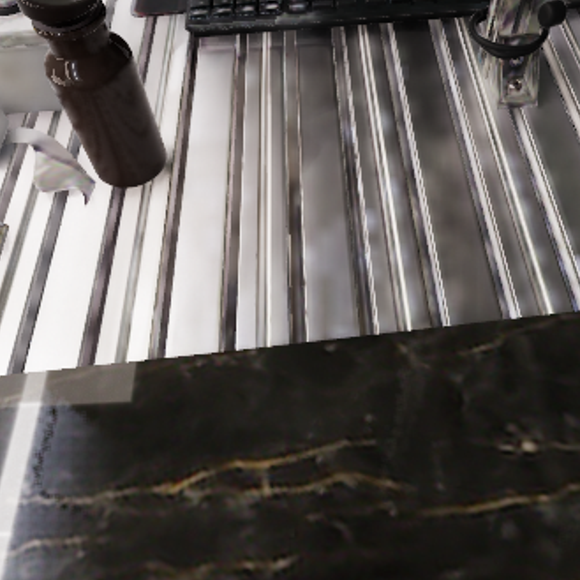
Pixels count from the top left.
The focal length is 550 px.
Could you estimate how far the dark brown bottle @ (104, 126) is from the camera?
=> 0.342 meters, roughly.
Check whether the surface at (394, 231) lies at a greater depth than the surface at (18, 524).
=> Yes.
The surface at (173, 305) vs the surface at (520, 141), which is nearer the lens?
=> The surface at (173, 305), it seems.
